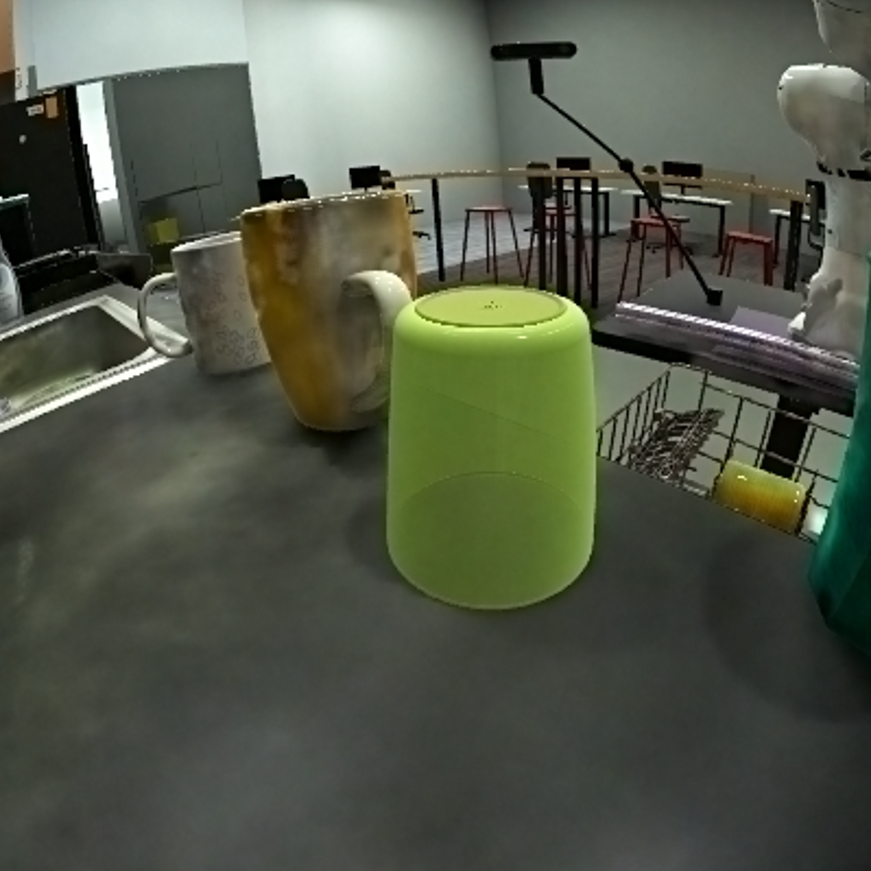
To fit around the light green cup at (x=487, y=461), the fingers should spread 0.06 m.
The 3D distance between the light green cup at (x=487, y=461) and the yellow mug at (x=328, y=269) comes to 0.12 m.
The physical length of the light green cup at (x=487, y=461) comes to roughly 0.10 m.
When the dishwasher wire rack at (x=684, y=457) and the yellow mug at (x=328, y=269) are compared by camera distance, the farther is the dishwasher wire rack.
